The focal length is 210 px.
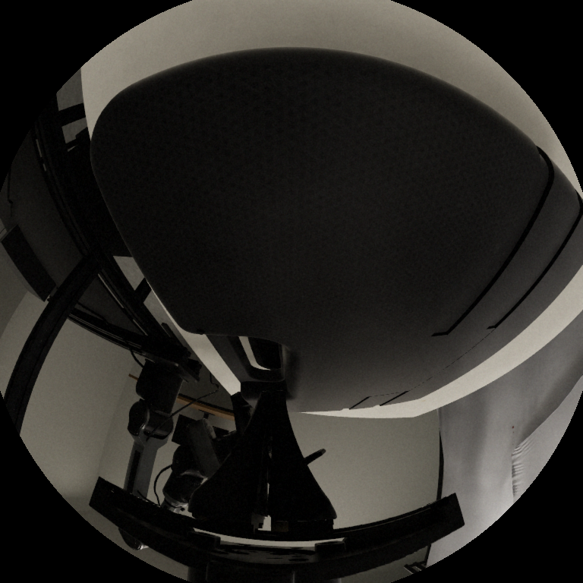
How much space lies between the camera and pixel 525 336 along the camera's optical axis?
0.169 meters

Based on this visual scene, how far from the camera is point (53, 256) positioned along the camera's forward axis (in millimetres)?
242

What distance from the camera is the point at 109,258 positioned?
0.838ft

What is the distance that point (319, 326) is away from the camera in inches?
2.54

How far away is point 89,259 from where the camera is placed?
0.697 ft

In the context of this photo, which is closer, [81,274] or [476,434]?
[81,274]

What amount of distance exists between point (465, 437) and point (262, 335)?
107.7 cm

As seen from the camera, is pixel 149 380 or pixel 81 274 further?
pixel 149 380

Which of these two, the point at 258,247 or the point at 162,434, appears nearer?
the point at 258,247

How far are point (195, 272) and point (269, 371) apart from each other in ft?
0.463

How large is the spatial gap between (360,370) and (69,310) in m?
0.360

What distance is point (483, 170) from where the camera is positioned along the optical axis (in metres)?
0.024

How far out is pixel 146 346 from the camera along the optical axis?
1.280ft

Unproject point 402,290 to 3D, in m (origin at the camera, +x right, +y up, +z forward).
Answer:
(0.029, 0.000, 0.051)

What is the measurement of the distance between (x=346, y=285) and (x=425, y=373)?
119mm

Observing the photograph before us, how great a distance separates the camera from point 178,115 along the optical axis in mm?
21

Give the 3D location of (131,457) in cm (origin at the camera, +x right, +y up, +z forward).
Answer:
(-32.9, -34.1, 25.0)
